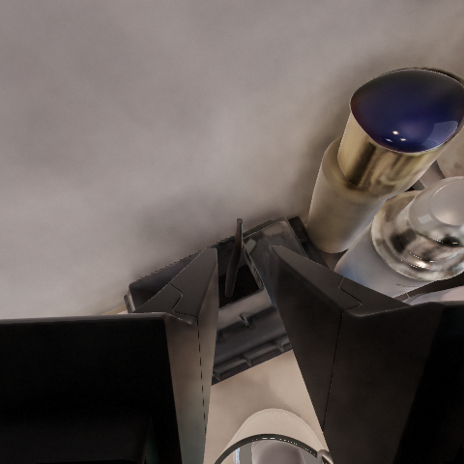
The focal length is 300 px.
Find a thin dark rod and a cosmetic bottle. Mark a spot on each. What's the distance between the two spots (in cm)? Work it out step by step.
Thin dark rod: at (233, 261), depth ≈ 15.8 cm
Cosmetic bottle: at (407, 230), depth ≈ 13.3 cm
Difference across the image ≈ 7.7 cm
Depth difference = 15.8 − 13.3 = 2.5 cm
Straight-line distance = √(difference across the image² + depth difference²) = √(7.7² + 2.5²) = 8.1 cm
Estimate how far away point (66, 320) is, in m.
0.04
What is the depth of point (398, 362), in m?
0.05
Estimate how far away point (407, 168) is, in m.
0.14
